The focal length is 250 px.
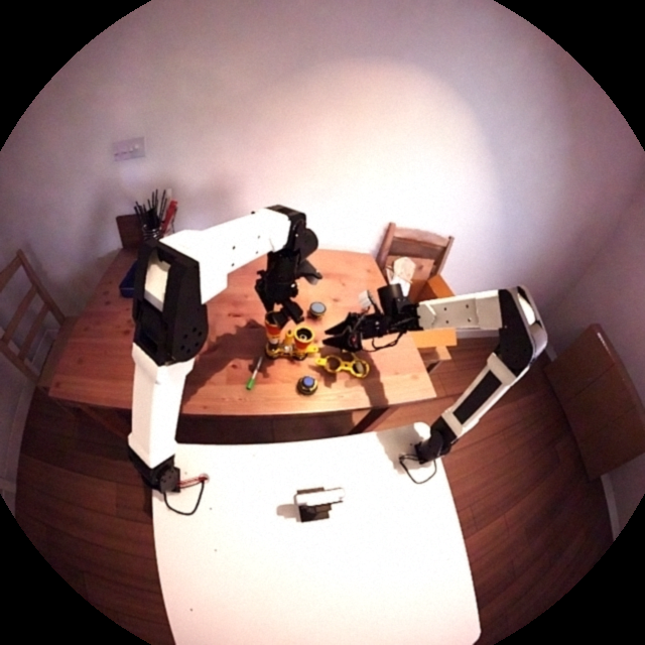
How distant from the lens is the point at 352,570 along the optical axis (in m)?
0.33

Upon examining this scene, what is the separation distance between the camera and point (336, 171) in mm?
856

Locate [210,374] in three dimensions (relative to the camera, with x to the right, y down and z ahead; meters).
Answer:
(-0.289, 0.134, 0.594)

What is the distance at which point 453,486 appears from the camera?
3.750 feet

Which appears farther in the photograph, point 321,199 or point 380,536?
point 321,199

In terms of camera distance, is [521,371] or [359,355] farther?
[359,355]

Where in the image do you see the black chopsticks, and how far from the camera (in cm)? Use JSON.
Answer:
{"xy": [147, 227], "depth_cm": 70.8}

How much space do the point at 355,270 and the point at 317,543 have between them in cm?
94.2

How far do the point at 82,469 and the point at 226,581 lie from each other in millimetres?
1249

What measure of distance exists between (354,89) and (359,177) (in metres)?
0.37

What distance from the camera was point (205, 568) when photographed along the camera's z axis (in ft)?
0.91

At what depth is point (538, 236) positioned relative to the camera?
48.29 inches

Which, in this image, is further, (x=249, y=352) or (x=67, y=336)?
(x=67, y=336)

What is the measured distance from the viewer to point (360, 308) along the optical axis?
87.2 centimetres

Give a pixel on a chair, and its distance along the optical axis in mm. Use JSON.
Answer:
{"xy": [46, 384], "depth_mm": 614}

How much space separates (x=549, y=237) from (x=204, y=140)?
7.139ft

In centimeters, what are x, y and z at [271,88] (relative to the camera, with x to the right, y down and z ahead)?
(-16.9, -77.9, 56.6)

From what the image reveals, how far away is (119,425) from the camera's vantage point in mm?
691

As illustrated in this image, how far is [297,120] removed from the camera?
26.64 inches
